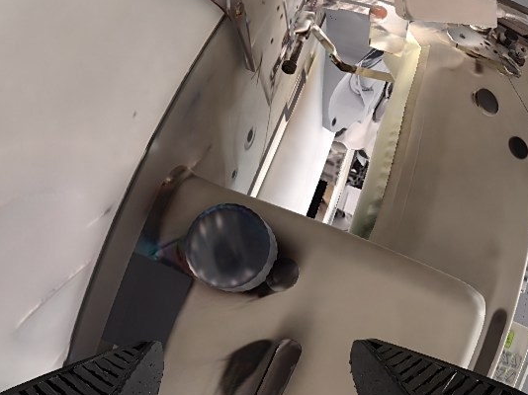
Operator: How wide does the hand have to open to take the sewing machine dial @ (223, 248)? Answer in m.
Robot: around 0.041 metres
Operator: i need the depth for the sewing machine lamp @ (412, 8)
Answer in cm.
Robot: around 14.7 centimetres
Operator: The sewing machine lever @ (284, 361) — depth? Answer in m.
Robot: around 0.129 metres
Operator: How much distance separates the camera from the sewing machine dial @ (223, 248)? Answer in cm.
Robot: around 13.5 centimetres
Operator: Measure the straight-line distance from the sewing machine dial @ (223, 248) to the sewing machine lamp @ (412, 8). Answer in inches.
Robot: around 7.2 inches
